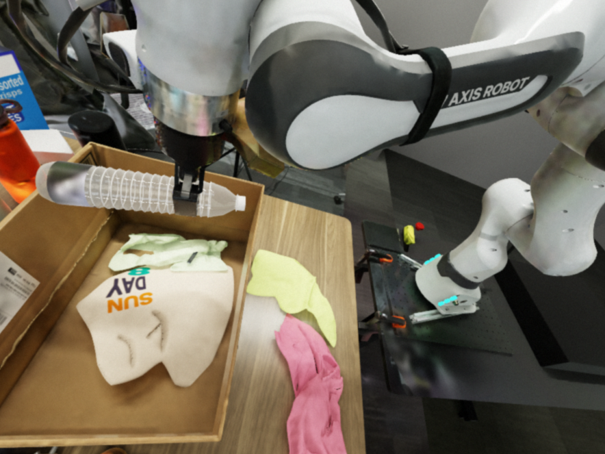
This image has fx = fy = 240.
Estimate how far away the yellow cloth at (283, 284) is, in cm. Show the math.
Actual size ≈ 28.2 cm
Opposite edges: (252, 264), (333, 315)
Apparent size = √((333 − 252)² + (315 − 264)²) = 96 px
Distance = focal length × actual size ÷ apparent size = 240 × 28.2 ÷ 96 = 70.5 cm
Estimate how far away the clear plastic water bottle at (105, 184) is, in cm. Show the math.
Actual size ≈ 5.6 cm
Opposite edges: (103, 206), (107, 167)
Apparent size = √((107 − 103)² + (206 − 167)²) = 39 px
Distance = focal length × actual size ÷ apparent size = 240 × 5.6 ÷ 39 = 34.5 cm
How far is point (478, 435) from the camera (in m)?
1.322
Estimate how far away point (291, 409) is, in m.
0.523
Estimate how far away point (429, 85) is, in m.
0.152
